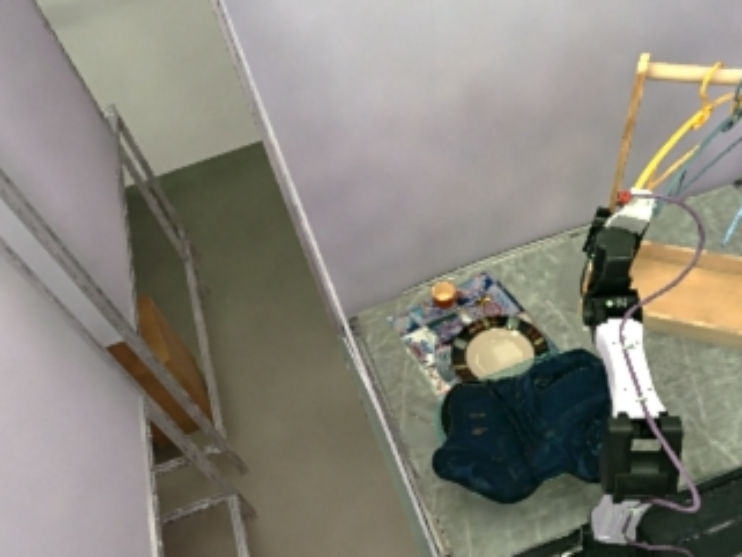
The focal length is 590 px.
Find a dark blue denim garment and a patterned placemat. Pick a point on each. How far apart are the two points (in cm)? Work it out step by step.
Dark blue denim garment: pixel (500, 474), depth ≈ 110.6 cm
Patterned placemat: pixel (435, 368), depth ≈ 142.2 cm
Offset in the image plane ≈ 20.6 cm
Depth offset = 142.2 - 110.6 = 31.6 cm
Total distance = √(offset in the image plane² + depth offset²) = √(20.6² + 31.6²) = 37.7 cm
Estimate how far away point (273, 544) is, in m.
2.186
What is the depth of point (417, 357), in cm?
145.0
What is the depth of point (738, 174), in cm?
163.2
